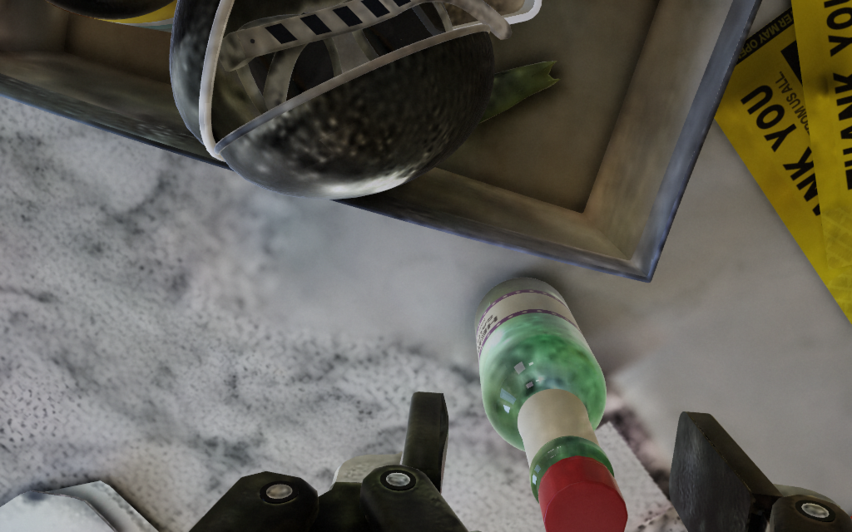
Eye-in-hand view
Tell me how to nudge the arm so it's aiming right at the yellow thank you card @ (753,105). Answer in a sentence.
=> Translate 11.9 cm to the right and 7.1 cm up.
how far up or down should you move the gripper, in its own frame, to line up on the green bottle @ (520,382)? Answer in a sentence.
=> The gripper's vertical error to the green bottle @ (520,382), expressed in its own frame, is 2.7 cm down.
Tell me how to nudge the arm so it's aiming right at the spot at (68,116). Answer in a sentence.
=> Translate 14.9 cm to the left and 6.9 cm up.
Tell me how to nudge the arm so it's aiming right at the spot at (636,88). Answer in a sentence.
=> Translate 6.0 cm to the right and 7.8 cm up.
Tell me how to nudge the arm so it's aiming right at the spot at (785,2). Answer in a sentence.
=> Translate 13.0 cm to the right and 11.7 cm up.
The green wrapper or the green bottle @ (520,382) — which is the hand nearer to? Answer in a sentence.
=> Go with the green bottle.
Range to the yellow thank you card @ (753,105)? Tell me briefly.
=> Somewhere near 34.4 cm.
